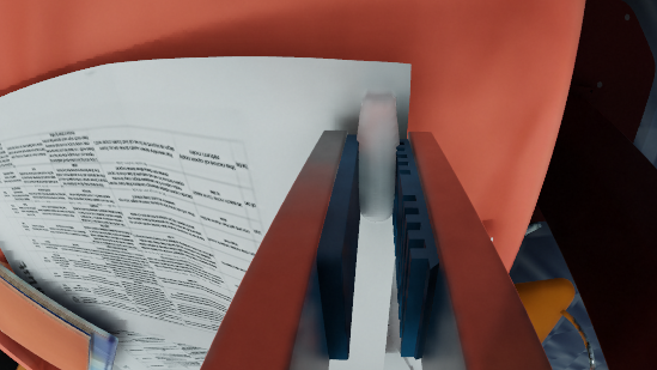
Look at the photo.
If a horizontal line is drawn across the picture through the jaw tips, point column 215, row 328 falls below it.
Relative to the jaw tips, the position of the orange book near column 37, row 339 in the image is lower.
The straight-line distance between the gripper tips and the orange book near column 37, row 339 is 15.7 inches.
